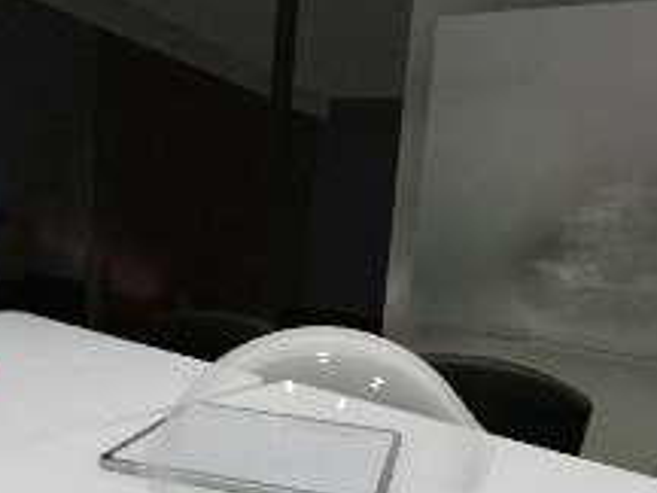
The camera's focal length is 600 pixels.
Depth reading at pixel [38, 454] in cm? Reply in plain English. It's roughly 75.7 cm from the lens.
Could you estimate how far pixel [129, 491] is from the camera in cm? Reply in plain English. That's 67.4 cm.
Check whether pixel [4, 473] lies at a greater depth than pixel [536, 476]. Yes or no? no
